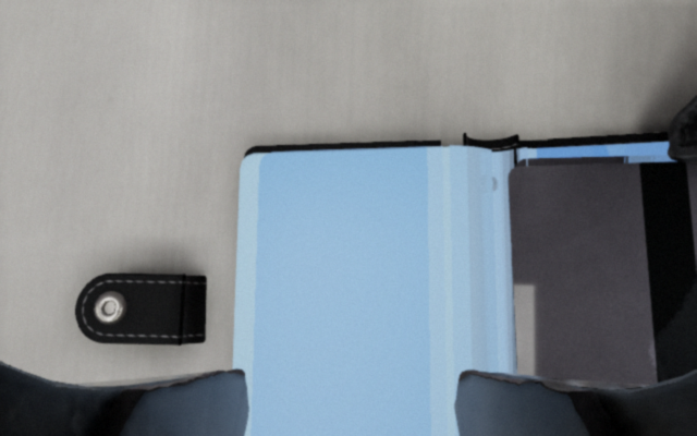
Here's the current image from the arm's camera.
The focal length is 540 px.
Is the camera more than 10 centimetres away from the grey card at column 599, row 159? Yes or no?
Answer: Yes
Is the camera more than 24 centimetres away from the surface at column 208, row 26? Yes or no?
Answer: No
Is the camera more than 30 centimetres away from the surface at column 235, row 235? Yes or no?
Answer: No
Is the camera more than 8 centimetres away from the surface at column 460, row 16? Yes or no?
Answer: Yes
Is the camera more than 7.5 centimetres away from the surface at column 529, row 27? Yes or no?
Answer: Yes
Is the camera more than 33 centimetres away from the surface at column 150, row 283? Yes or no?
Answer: No
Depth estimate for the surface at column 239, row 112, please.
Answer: 18.2 centimetres
